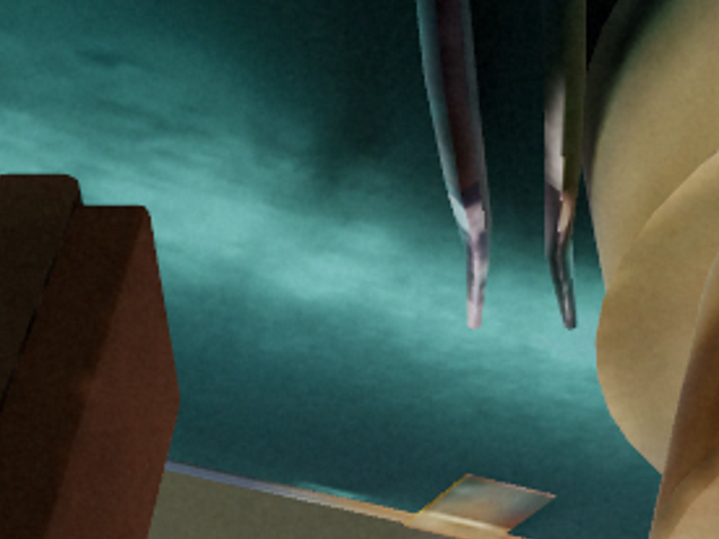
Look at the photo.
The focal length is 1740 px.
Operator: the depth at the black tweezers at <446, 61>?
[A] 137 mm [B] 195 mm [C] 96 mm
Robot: A
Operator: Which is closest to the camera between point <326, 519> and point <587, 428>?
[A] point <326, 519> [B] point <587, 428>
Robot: B
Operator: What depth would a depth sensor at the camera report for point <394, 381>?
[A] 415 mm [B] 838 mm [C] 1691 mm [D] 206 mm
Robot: D
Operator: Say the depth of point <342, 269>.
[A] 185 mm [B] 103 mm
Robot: A
